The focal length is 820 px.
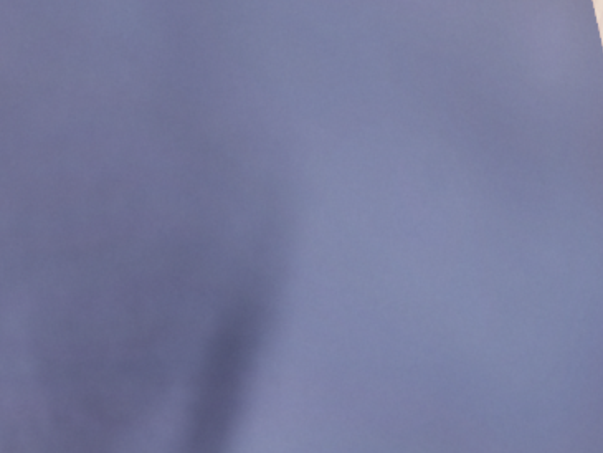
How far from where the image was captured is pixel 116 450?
0.521ft

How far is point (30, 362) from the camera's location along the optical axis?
0.153 m

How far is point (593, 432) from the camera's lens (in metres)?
0.253

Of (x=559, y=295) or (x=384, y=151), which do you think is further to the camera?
(x=559, y=295)

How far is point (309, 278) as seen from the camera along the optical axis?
19.8 centimetres

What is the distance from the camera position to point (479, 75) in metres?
0.263

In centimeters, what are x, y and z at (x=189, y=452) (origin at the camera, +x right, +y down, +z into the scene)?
(-2.3, 4.6, 16.8)

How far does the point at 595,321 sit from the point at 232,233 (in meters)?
0.141

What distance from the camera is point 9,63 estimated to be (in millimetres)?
164

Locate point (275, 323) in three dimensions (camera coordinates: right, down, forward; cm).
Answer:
(-0.6, 2.2, 18.9)

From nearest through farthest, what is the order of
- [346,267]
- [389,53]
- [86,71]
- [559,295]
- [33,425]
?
[33,425] < [86,71] < [346,267] < [389,53] < [559,295]

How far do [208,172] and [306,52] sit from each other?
5.0cm

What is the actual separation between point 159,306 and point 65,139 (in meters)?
0.040

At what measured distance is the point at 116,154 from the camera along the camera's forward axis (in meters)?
0.174

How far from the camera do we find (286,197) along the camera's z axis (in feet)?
0.657

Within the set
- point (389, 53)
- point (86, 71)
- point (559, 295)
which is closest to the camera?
point (86, 71)

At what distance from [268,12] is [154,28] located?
36 mm

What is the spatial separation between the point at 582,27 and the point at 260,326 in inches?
7.83

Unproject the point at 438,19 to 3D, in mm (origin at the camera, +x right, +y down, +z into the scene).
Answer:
(43, -66, 257)

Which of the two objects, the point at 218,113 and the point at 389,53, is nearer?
the point at 218,113

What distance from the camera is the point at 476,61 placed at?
263 mm

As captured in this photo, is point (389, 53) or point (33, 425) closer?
point (33, 425)

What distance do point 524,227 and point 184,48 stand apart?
12.5cm
